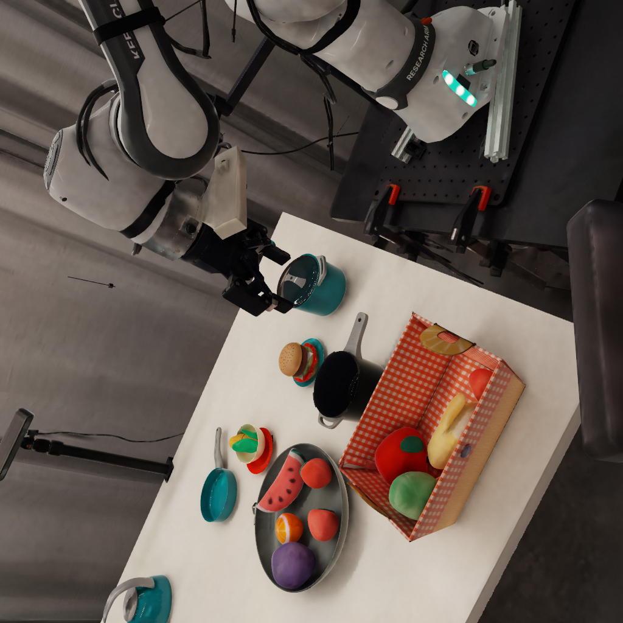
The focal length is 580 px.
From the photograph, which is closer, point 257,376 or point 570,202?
point 570,202

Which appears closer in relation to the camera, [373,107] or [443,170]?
[443,170]

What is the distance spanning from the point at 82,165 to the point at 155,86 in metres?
0.129

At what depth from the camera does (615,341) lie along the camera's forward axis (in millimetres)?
363

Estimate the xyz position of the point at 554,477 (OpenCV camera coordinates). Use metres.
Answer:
(0.628, 0.428, 1.506)

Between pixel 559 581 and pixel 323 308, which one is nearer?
pixel 323 308

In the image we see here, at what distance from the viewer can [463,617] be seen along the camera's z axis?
2.504 feet

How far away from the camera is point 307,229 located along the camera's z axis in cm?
134.1

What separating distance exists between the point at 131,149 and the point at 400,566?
686mm

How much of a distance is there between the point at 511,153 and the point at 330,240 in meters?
0.477

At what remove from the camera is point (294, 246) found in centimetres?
136.3

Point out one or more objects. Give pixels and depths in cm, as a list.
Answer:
- teal kettle (160,598): 131.7 cm
- black pot (344,387): 105.8 cm
- teal pot (325,303): 113.7 cm
- halved orange (290,527): 101.8 cm
- teal frying pan (220,507): 128.1 cm
- lid (306,272): 113.5 cm

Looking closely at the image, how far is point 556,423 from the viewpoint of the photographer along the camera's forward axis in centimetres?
74.1

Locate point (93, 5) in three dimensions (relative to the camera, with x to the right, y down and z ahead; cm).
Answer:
(-20.0, -28.1, 53.5)

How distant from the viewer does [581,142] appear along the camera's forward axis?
790mm

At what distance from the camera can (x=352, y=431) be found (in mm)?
1030

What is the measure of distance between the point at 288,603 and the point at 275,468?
235 millimetres

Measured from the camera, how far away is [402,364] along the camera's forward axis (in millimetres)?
871
